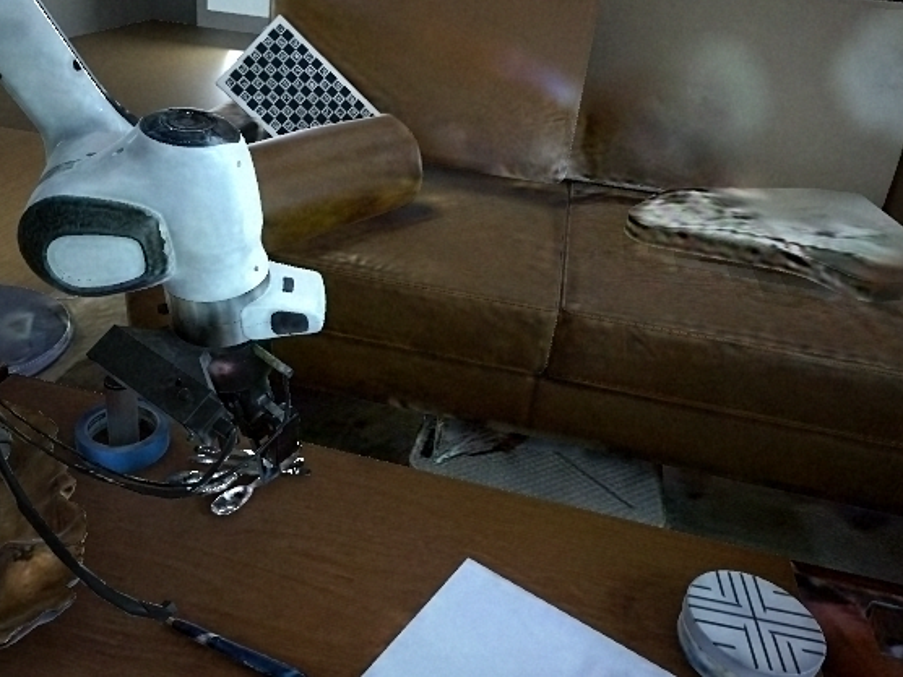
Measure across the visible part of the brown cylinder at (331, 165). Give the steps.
Real span ≈ 17.7 cm
Opposite edges: (320, 125), (348, 225)
Span in pixels = √((348 - 320)² + (225 - 125)²) = 104 px
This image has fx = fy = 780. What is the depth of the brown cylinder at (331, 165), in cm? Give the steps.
Distance = focal length × real span / span in pixels = 780 × 17.7 / 104 = 132.8 cm
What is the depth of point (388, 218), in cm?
147.5
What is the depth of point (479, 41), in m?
1.601
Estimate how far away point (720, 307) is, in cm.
125.5
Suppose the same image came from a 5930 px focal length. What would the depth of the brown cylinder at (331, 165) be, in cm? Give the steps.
Distance = focal length × real span / span in pixels = 5930 × 17.7 / 104 = 1009.2 cm
